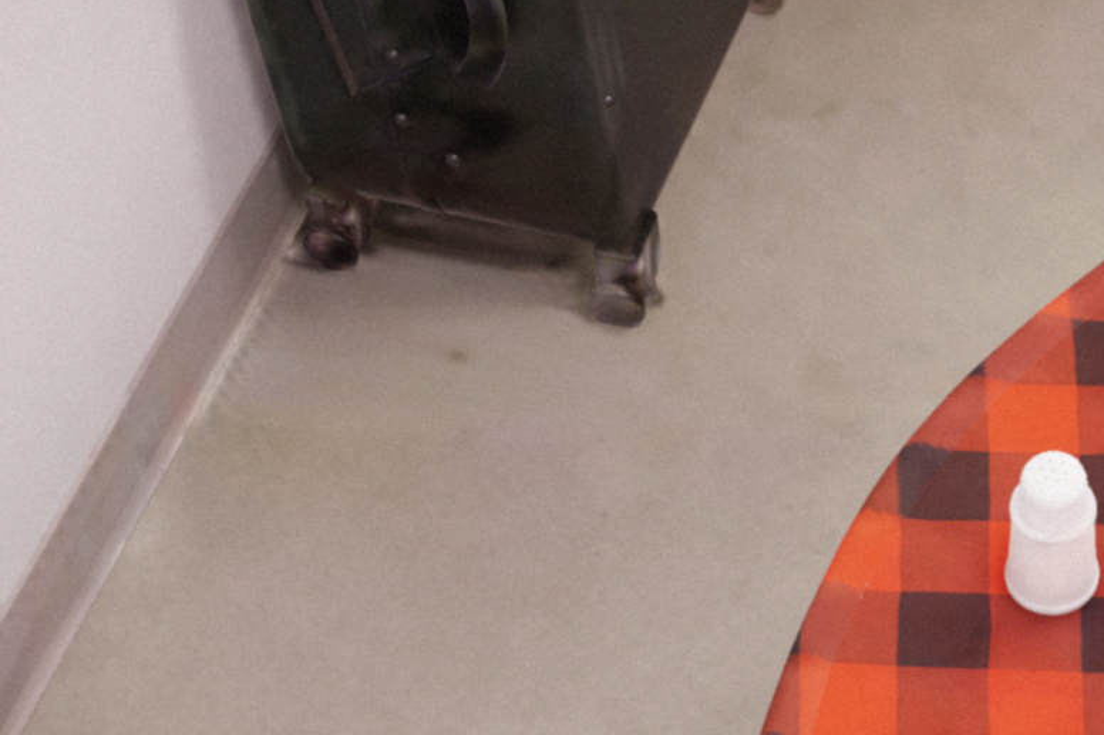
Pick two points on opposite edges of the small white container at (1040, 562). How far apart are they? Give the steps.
Actual size ≈ 3.7 cm
Opposite edges: (1010, 533), (1095, 533)
Size in pixels = 1095 − 1010 = 85 px
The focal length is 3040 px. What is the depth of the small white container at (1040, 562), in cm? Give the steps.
Depth = focal length × actual size / size in pixels = 3040 × 3.7 / 85 = 132.3 cm
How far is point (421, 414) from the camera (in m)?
2.42
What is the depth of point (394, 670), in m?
2.26
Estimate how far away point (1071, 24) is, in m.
2.66
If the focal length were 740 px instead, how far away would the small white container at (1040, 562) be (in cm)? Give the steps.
Depth = focal length × actual size / size in pixels = 740 × 3.7 / 85 = 32.2 cm
